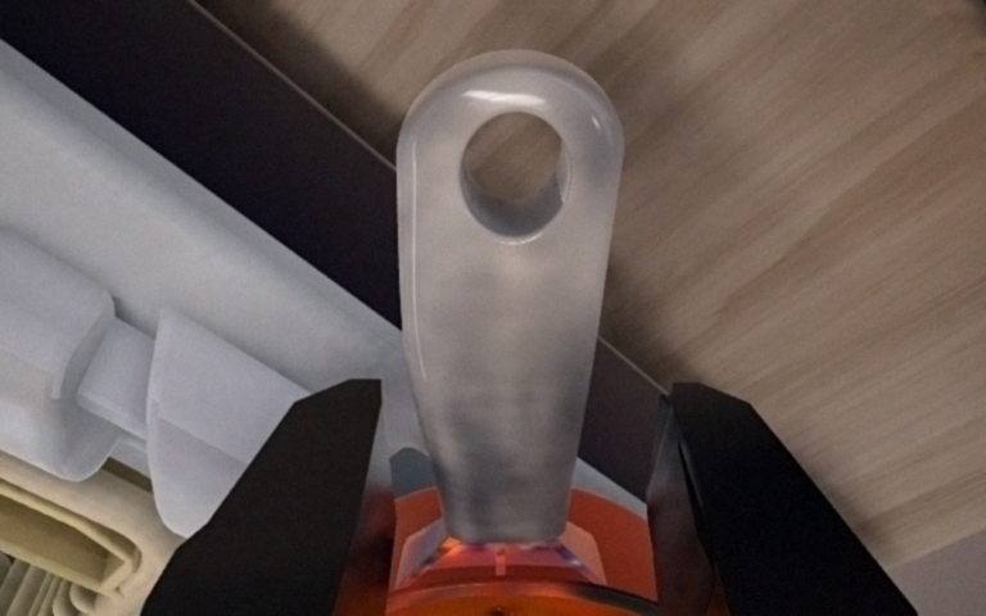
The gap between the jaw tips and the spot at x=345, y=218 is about 6.2 cm.
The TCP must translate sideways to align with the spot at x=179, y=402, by 5.0 cm to the left.
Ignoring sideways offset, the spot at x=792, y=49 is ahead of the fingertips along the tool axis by 10.3 cm.
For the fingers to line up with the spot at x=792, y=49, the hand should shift 6.8 cm to the right.
